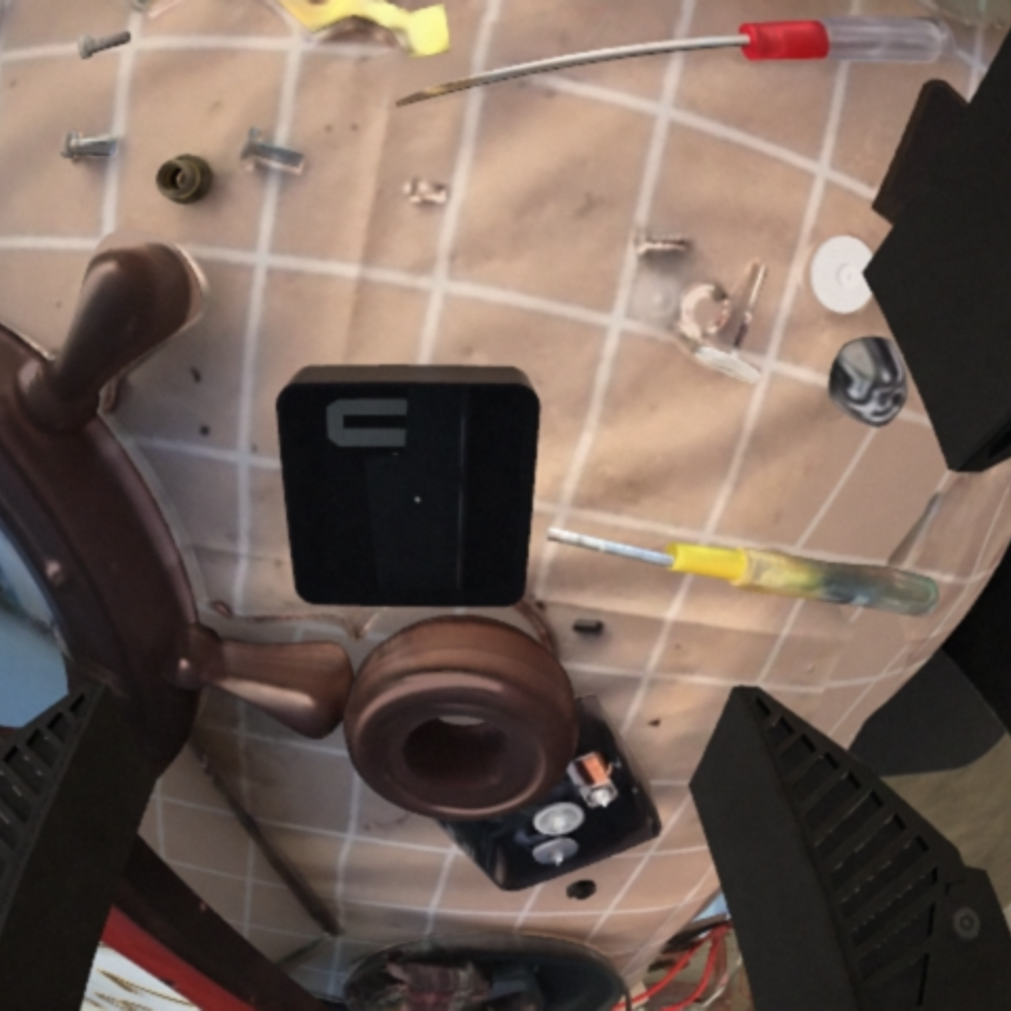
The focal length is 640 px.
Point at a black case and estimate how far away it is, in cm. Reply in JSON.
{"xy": [496, 536], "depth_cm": 16.3}
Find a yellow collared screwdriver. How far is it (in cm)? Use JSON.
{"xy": [786, 569], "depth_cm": 15.4}
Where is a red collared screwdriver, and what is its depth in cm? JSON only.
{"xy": [870, 28], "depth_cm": 9.0}
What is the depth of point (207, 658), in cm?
15.3
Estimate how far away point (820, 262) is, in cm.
12.6
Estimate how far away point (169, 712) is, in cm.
16.2
